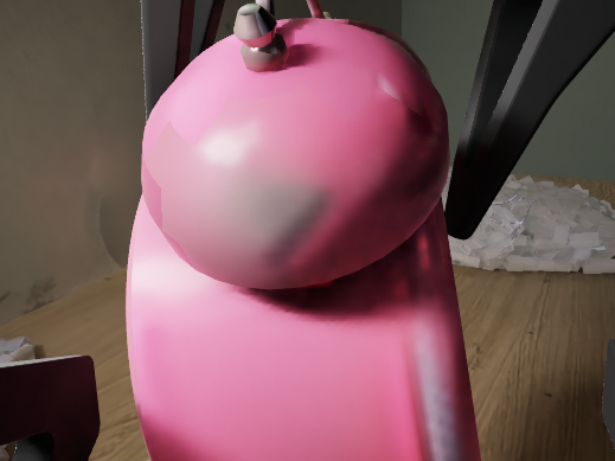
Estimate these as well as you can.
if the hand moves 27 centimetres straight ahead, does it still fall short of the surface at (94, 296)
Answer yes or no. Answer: yes
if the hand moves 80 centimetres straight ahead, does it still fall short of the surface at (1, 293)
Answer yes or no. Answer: no
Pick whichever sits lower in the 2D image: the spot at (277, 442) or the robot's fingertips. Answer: the spot at (277, 442)
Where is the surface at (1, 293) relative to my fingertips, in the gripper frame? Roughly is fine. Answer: left 26 centimetres, down 10 centimetres, forward 32 centimetres
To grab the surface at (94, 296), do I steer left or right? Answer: left
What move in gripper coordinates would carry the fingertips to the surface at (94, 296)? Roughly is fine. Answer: left 21 centimetres, down 11 centimetres, forward 35 centimetres
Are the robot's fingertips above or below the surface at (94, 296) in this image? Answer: below
